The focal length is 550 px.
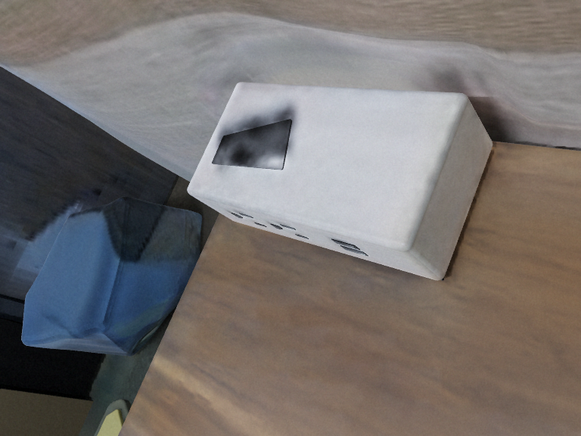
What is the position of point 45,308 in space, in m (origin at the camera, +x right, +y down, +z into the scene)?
(-0.588, 0.217, 1.314)

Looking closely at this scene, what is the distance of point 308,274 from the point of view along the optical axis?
0.290 m

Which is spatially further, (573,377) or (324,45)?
(324,45)

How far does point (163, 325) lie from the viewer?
1.595m

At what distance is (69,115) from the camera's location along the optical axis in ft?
4.907

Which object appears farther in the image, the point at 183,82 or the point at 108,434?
the point at 108,434

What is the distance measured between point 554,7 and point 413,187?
0.079m

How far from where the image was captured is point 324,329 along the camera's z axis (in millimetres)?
272

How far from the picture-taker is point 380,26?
218 millimetres

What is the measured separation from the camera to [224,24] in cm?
29.8

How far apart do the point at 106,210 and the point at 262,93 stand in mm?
1124

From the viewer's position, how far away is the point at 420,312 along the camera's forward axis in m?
0.247

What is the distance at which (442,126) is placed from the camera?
0.728ft

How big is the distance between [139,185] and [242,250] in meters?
1.458

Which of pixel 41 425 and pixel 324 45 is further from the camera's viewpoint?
pixel 41 425

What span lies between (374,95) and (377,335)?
111 mm

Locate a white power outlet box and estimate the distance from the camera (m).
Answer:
[410, 172], 0.222 m

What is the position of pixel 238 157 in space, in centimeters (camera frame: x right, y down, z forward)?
(-2.7, -3.1, 28.2)
